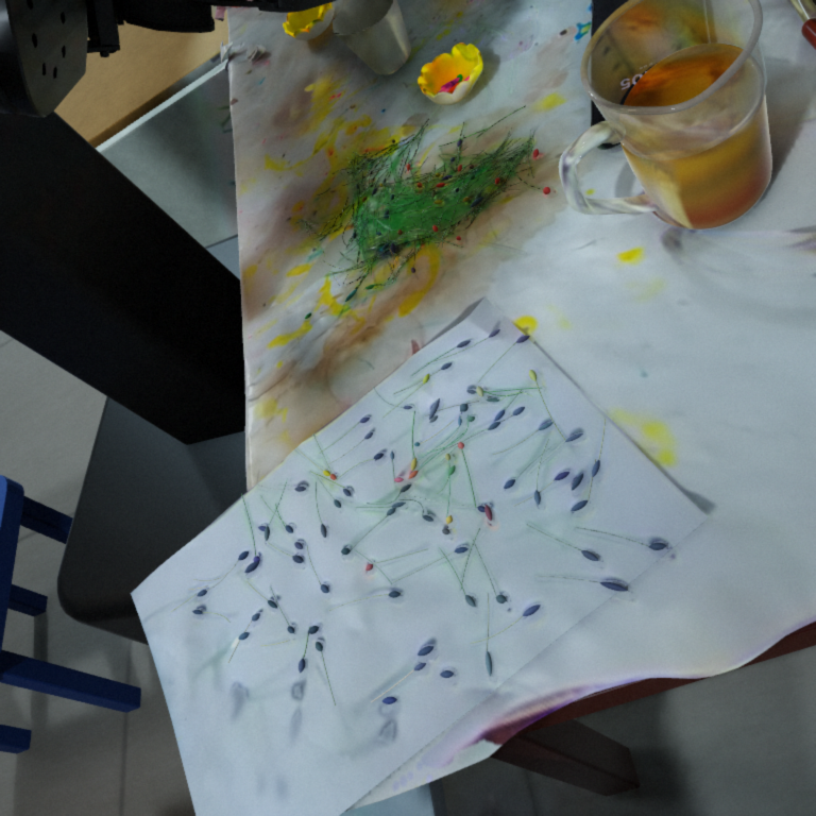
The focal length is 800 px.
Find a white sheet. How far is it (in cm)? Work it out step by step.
Location: (395, 460)
Edges: (177, 743), (598, 406)
Apparent size = sqrt((598 - 177)^2 + (743 - 406)^2) = 539 px
Real size ≈ 29.6 cm
Distance from the camera = focal length * real size / apparent size = 800 * 29.6 / 539 = 43.9 cm
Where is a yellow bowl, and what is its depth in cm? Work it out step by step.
Location: (471, 64)
Edges: (425, 94), (482, 56)
Apparent size = sqrt((482 - 425)^2 + (94 - 56)^2) = 69 px
Real size ≈ 5.0 cm
Distance from the camera = focal length * real size / apparent size = 800 * 5.0 / 69 = 58.0 cm
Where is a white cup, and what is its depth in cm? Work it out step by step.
Location: (381, 23)
Edges: (356, 53), (399, 9)
Apparent size = sqrt((399 - 356)^2 + (53 - 9)^2) = 62 px
Real size ≈ 5.0 cm
Distance from the camera = focal length * real size / apparent size = 800 * 5.0 / 62 = 64.5 cm
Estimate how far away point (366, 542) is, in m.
0.448
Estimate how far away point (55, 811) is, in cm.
117.1
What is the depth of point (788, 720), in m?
0.777
